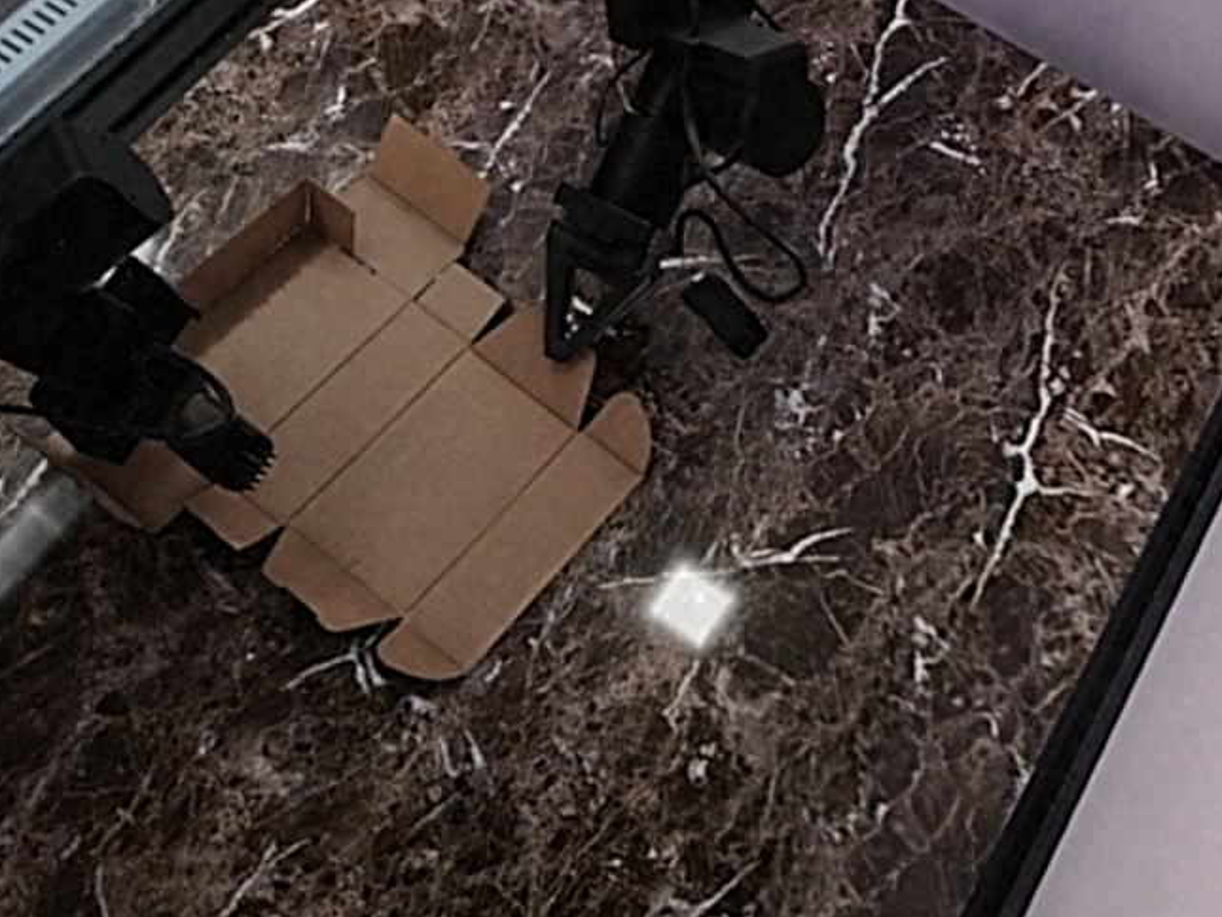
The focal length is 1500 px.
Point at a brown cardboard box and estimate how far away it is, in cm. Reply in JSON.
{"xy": [489, 493], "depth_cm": 92.2}
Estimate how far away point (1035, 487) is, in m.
0.988
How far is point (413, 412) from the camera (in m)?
0.937
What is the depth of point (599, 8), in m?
1.112
